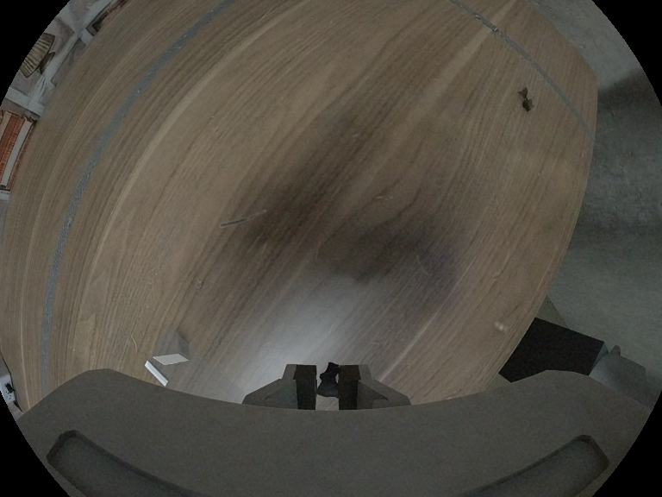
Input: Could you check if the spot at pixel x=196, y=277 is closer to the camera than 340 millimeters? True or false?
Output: true
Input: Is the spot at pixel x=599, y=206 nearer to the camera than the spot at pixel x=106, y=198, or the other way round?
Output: the spot at pixel x=106, y=198
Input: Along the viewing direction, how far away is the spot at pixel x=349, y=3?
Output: 173 millimeters
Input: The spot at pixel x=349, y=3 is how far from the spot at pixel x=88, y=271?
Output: 400 millimeters
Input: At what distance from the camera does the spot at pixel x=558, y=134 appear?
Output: 183 millimeters
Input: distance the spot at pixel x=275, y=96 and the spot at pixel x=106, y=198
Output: 193 millimeters
